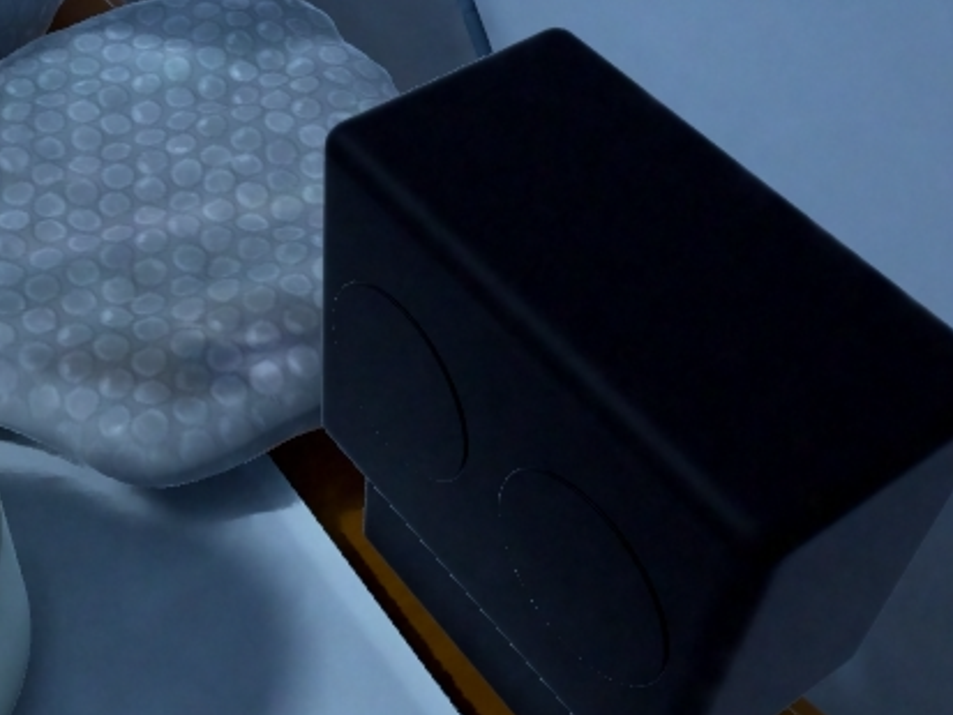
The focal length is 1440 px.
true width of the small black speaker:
14.1 cm.
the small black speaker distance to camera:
24.4 cm.
